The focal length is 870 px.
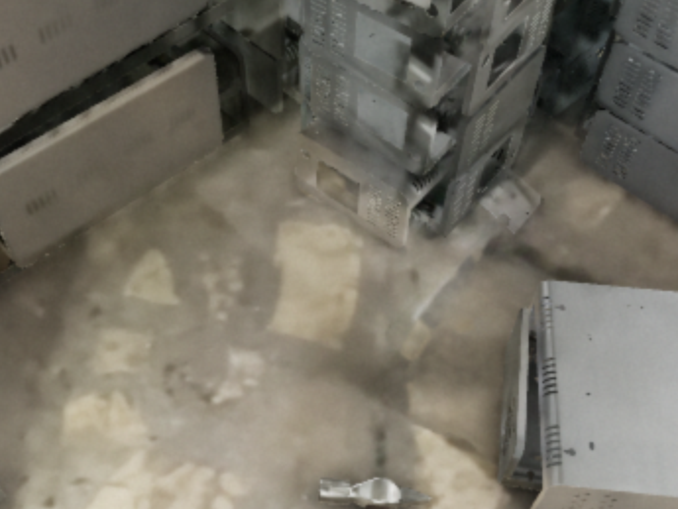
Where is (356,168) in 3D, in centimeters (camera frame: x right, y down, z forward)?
(2.3, -11.2, 113.0)

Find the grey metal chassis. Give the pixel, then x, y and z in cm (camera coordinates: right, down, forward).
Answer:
(657, 488), at (32.0, 23.5, 87.3)

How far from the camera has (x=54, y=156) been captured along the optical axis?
955 mm

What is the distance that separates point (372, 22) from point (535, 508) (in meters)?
0.626

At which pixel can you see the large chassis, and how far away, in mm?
[20, 54], 842 mm

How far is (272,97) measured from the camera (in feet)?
4.301

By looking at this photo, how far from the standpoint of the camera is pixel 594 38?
1.268m

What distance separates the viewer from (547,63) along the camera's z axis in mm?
1264

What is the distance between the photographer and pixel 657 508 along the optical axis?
896mm

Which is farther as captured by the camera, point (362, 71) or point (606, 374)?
point (362, 71)

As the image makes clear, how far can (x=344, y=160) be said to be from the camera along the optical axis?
113.6 centimetres

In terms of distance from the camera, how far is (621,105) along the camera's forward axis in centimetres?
117.6

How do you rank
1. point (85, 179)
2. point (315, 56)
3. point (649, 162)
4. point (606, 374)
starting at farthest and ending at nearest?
1. point (649, 162)
2. point (315, 56)
3. point (85, 179)
4. point (606, 374)

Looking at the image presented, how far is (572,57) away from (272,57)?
43.1 cm

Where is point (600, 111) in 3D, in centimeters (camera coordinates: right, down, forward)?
(36.0, -19.8, 121.1)

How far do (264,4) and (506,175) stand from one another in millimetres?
411

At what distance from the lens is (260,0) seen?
1.185 m

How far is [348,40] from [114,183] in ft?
1.081

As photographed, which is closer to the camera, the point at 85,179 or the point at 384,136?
the point at 85,179
